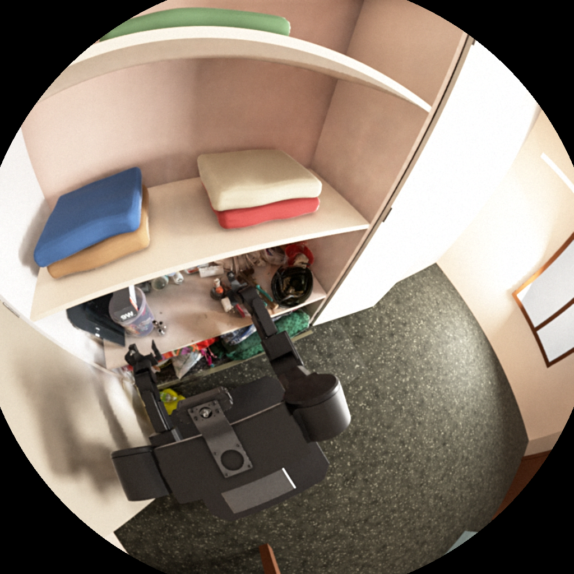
- For this image, determine the depth of the red coil at (305,250). Give it in metres.
= 1.043
- Which one's further back, the black cable coil at (279,289) or the blue folded cloth at (100,212)?
= black cable coil
- How far into the scene is the spot at pixel (271,481), counting from the camera, in metres?
= 0.332
